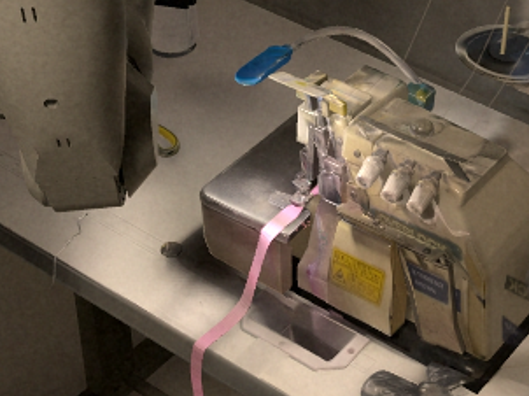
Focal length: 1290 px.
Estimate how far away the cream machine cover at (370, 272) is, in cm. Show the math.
Physical size ≈ 18.6 cm
Endpoints: (308, 241), (456, 317)
Apparent size = √((456 - 308)² + (317 - 241)²) = 166 px
Depth = focal length × physical size / apparent size = 1290 × 18.6 / 166 = 144.5 cm
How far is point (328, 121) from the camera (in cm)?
135.9
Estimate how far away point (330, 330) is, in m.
1.414
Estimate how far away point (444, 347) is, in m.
1.376
